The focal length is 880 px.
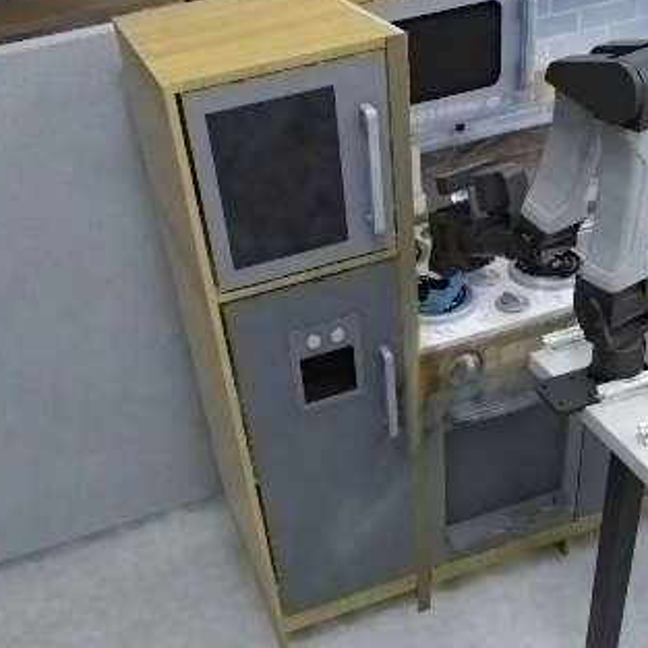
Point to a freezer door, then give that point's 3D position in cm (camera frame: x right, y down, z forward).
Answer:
(278, 191), at (-5.8, -16.4, 113.2)

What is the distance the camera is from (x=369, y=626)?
5.329ft

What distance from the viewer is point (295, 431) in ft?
4.344

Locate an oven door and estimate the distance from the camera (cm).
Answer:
[495, 446], 150.4 cm

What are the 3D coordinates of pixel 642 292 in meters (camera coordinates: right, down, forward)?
(0.384, -0.035, 1.077)

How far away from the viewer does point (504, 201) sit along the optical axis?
1176 mm

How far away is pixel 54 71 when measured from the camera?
4.667 feet

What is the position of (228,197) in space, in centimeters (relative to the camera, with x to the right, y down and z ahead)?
(-11.9, -15.4, 111.3)

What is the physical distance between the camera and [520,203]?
1.173 meters

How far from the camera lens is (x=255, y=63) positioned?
3.481 feet

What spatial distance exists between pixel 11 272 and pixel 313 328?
61.9 cm

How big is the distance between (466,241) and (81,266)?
2.335ft

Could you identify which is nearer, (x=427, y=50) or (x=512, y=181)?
(x=512, y=181)

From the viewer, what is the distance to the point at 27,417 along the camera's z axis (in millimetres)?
1685

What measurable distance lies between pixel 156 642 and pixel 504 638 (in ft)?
2.186

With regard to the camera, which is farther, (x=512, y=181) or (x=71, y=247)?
(x=71, y=247)

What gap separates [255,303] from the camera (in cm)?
119.6

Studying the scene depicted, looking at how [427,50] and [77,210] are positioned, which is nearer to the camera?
[427,50]

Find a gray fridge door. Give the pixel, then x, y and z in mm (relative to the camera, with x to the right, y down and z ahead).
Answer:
[326, 404], at (3, 123, 1316)

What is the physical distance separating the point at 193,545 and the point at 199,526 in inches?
2.24
